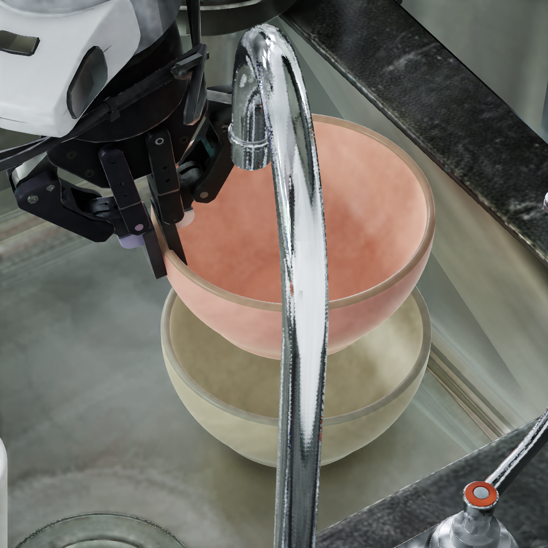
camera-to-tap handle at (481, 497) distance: 0.945m.
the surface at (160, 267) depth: 1.127m.
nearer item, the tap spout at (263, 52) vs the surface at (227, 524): The tap spout at (263, 52).
